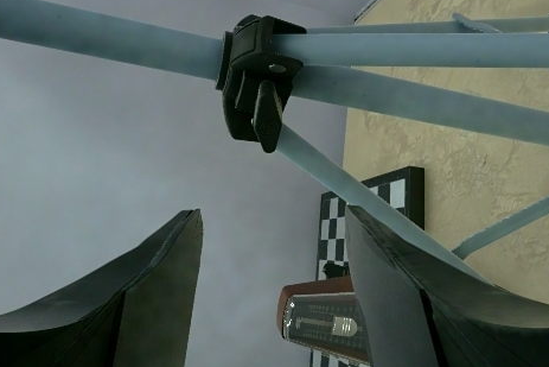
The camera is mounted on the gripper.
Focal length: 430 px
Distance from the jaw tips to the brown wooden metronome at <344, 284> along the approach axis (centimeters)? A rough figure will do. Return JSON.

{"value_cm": 9}

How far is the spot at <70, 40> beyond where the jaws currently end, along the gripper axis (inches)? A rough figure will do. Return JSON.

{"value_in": 3}

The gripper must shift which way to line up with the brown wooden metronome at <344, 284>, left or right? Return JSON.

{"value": "right"}

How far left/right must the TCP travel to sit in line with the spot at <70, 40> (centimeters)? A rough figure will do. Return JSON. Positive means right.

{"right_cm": -8}

